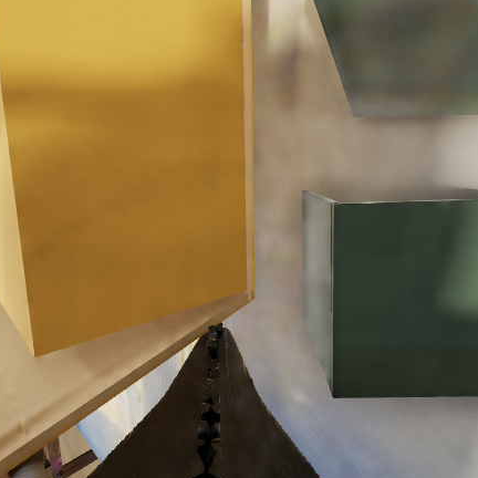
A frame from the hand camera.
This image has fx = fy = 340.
Compared with the jaws, is the point at (x=388, y=70) on the left or the right?
My answer: right.
What is the two-direction offset between the gripper axis and the point at (x=220, y=29)? (Unit: cm)
Approximately 0.2 centimeters right and 7.9 centimeters up.
Teleop check — nudging the hand 4 centimeters forward, would it still be short of the point at (x=242, y=35)?
no
If I want the fingers aimed exactly at the point at (x=242, y=35), how do I shift them without going forward? (Unit: cm)
Roughly 0.7 centimeters right and 7.7 centimeters up.
Along the gripper's own up/down axis, how far is the point at (x=388, y=70) from the gripper's pointing line? (Unit: cm)
Offset is 7.0 centimeters up.
What is the remaining forward travel for the fingers to reach the point at (x=220, y=29)? (Unit: cm)
Around 1.6 centimeters to go.
Measured only along the gripper's pointing direction, how far away from the fingertips is the point at (x=388, y=70)? (Unit: cm)
That'd be 1.5 centimeters.
